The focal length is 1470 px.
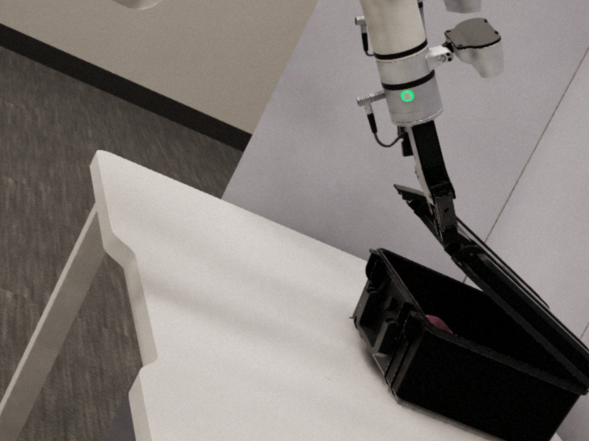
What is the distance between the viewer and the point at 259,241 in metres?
2.051

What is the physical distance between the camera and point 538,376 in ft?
5.406

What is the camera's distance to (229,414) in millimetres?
1372

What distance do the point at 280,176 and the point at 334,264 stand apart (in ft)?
0.562

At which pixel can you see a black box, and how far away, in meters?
(524, 367), 1.641 meters

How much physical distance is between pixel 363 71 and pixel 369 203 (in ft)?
0.669

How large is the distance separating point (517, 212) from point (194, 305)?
0.746 meters

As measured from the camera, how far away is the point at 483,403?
1.657 metres

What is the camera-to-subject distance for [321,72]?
7.114 ft

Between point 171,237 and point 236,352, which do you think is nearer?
point 236,352

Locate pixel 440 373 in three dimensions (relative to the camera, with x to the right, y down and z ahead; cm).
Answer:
(16.2, 17.0, 163.5)

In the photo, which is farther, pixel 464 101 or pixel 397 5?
pixel 464 101

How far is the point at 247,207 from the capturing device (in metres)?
2.213

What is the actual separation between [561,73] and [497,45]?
2.376 feet

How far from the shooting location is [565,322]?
1.957 m

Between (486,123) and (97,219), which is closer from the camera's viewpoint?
(97,219)

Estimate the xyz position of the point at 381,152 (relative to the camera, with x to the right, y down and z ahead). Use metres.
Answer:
(0.131, -0.102, 2.218)

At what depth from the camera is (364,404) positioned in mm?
1589
